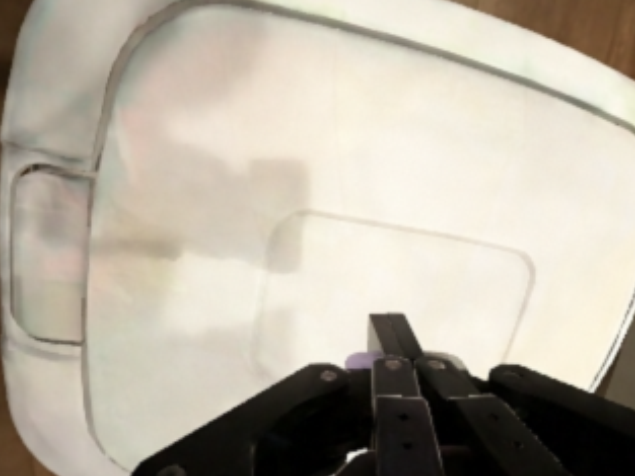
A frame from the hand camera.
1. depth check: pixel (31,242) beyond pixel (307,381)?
Yes
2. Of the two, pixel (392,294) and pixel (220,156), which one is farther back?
pixel (392,294)
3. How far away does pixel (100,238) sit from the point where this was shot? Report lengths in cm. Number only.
21.2
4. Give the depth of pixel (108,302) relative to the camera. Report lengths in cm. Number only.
22.0
